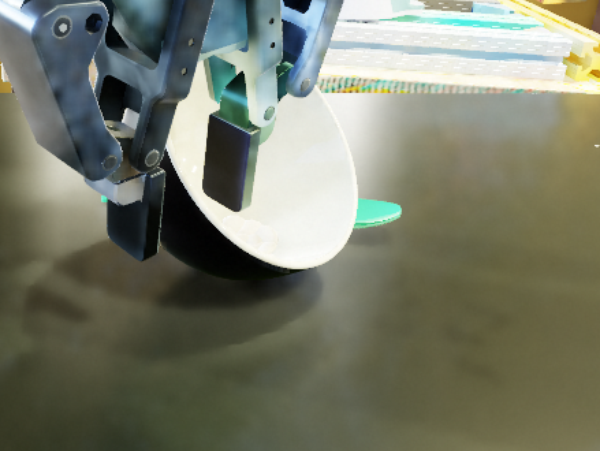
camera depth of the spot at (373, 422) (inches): 10.6
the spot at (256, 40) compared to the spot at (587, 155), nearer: spot at (256, 40)
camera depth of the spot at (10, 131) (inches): 19.2
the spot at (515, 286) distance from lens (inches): 14.5
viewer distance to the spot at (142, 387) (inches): 10.7
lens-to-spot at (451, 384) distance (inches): 11.5
